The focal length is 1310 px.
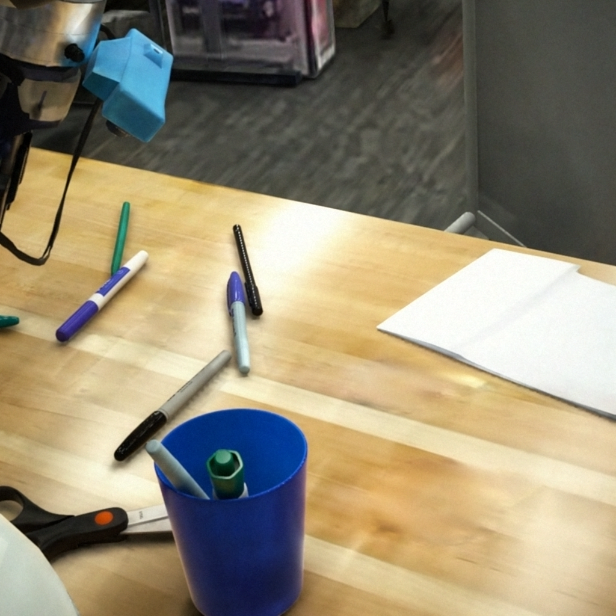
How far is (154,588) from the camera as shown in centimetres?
74.6

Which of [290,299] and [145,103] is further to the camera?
[290,299]

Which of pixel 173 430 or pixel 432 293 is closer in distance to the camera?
pixel 173 430

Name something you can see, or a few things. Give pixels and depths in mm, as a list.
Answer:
- white paper (502, 309): 978 mm
- marker (168, 408): 882 mm

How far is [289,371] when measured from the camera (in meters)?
0.931

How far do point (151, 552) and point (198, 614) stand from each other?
2.47 inches

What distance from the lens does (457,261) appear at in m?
1.054

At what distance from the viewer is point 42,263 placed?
985 millimetres

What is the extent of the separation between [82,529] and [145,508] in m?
0.041

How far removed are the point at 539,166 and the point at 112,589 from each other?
1.869 meters

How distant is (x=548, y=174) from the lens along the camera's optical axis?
2455mm

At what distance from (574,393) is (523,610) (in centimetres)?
20.7

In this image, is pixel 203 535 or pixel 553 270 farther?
pixel 553 270

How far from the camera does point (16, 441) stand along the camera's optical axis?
88.1 cm

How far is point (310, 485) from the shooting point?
0.816m

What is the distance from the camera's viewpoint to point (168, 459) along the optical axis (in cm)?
64.8

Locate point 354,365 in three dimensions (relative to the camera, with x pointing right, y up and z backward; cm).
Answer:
(3.3, -4.1, -93.2)

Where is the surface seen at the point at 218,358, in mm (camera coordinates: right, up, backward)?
(-64, -36, -936)
